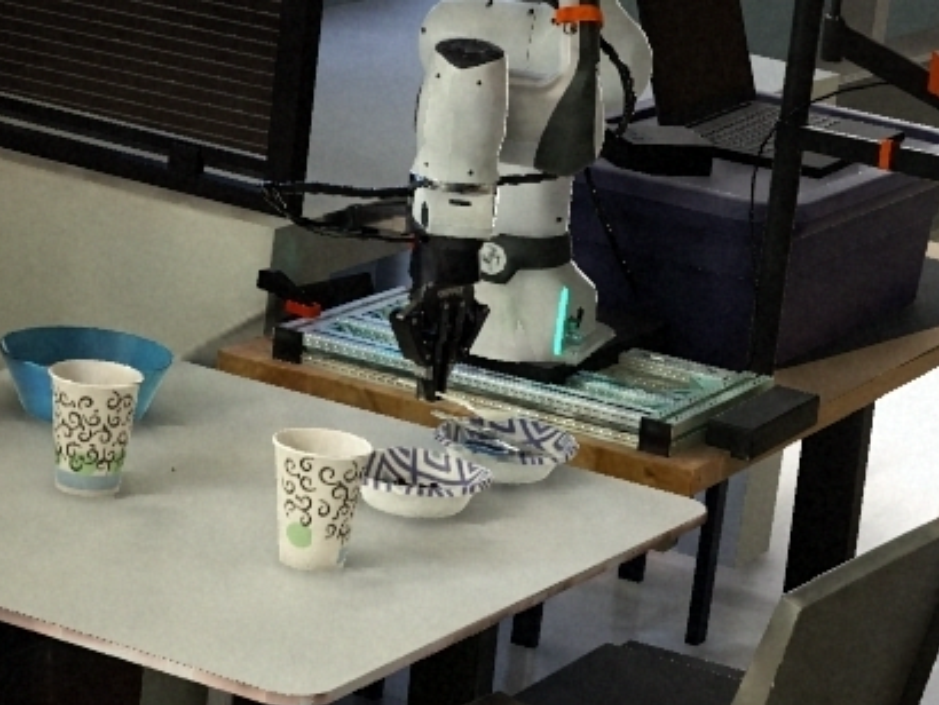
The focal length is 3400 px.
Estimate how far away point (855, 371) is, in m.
4.076
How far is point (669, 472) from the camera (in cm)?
364.1
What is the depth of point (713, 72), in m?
4.307
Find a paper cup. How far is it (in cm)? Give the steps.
Position in the image: (305, 458)
Endpoints: (322, 428), (322, 571)
Apparent size = 571 - 428 = 143 px
Actual size ≈ 13.5 cm
Distance = focal length * actual size / apparent size = 3400 * 13.5 / 143 = 321.0 cm
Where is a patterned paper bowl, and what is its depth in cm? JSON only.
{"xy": [417, 504], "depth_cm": 328.5}
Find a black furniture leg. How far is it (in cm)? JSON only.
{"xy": [708, 548], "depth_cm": 522.0}
